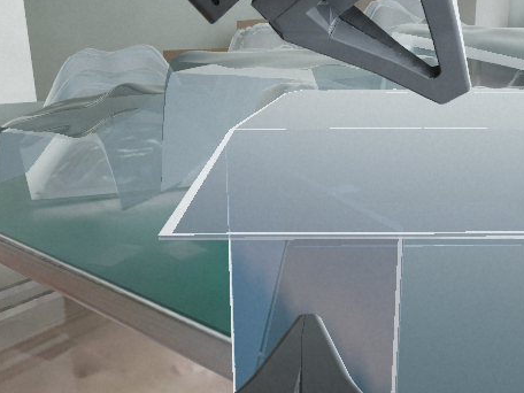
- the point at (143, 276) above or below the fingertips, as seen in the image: above
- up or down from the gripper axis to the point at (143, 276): down
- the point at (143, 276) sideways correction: 9.9 cm left
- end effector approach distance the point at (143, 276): 14.1 cm
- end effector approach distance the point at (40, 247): 18.4 cm
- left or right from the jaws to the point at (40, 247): left
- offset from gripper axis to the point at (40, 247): 18.3 cm left and 8.2 cm down
